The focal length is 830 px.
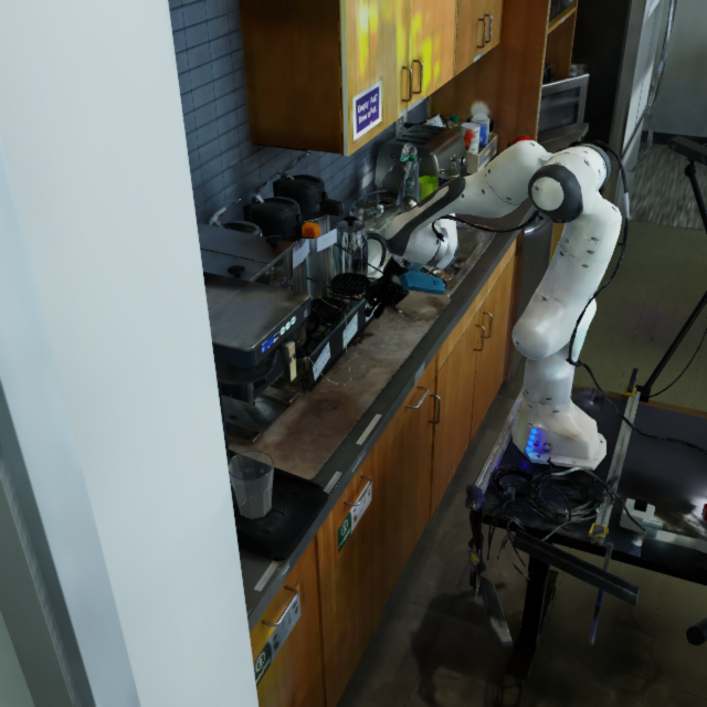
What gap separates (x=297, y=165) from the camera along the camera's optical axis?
2638 mm

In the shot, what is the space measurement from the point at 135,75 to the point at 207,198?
1.384m

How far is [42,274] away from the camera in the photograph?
767 mm

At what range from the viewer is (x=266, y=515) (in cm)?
171.6

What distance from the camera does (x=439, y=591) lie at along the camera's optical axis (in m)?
2.653

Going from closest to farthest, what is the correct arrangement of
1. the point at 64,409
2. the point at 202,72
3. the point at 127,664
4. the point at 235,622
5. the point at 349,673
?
the point at 64,409 → the point at 127,664 → the point at 235,622 → the point at 202,72 → the point at 349,673

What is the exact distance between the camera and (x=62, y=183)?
2.516 feet

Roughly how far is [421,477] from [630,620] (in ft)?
2.535

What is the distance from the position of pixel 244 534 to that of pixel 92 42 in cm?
108.4

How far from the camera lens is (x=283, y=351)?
146.9 centimetres

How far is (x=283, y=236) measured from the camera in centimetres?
212.8

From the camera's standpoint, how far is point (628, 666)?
2403 millimetres

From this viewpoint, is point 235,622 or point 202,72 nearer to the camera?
point 235,622

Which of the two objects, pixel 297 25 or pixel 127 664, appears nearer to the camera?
pixel 127 664

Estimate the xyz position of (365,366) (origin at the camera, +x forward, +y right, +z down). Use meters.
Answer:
(2.202, 0.031, 0.034)

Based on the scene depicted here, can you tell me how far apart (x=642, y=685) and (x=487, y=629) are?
0.457 metres

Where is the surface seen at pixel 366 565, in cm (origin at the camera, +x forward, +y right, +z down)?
(217.7, 3.3, 55.5)

